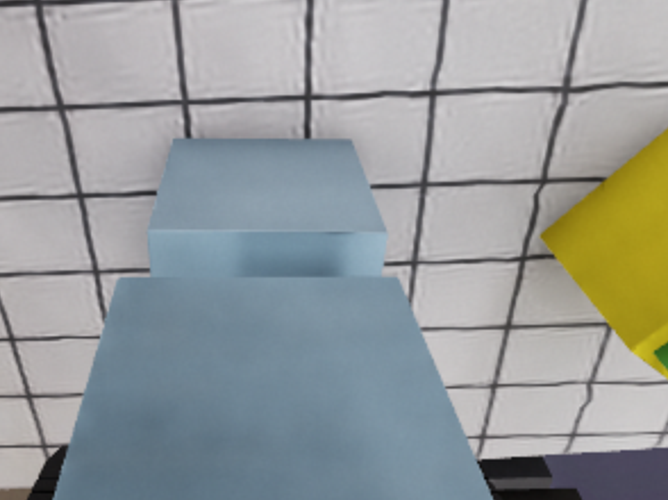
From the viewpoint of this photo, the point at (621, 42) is 9.0 in away.
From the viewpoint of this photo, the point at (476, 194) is 10.1 in away.
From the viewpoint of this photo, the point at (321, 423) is 4.2 in away.
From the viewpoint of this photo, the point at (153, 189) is 9.3 in away.
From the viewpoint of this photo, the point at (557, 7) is 8.6 in away.
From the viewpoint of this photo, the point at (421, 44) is 8.6 in away.
